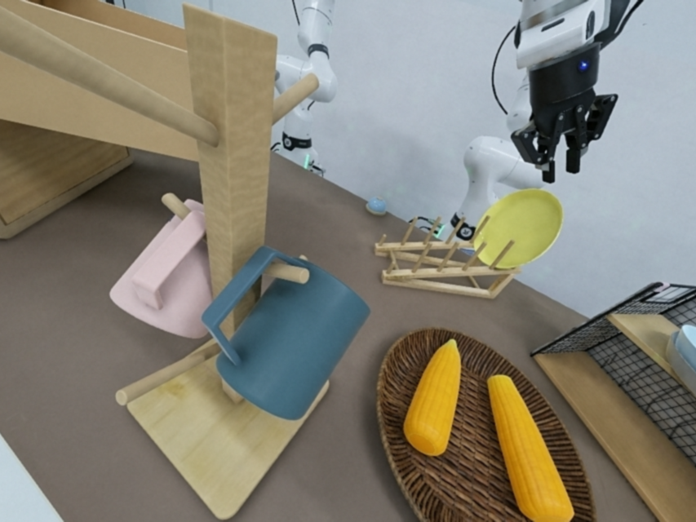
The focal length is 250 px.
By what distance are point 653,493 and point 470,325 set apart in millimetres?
301

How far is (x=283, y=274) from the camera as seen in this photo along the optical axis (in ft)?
0.492

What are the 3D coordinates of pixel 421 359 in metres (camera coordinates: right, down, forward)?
(0.121, 0.159, 0.401)

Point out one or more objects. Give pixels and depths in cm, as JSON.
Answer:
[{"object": "wooden dish rack", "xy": [489, 293], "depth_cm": 58.6}, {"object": "wooden mug rack", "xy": [230, 152], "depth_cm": 11.4}, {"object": "yellow corn", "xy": [432, 387], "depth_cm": 31.4}, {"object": "blue mug", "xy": [291, 374], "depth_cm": 15.6}]

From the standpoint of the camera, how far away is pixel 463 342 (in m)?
0.428

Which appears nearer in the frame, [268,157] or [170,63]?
[268,157]

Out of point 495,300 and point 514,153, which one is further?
point 514,153

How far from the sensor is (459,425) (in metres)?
0.334

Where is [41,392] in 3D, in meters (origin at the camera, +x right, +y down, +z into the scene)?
(-0.309, 0.133, 0.260)

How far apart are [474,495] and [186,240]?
38.9 cm

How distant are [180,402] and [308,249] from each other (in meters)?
0.344

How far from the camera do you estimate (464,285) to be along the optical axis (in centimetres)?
60.4

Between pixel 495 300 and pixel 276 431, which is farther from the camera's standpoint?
pixel 495 300

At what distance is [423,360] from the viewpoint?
39.9cm

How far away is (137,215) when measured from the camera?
0.490 metres

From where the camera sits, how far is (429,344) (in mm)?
417

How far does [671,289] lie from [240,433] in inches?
24.13

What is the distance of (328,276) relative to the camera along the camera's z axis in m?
0.172
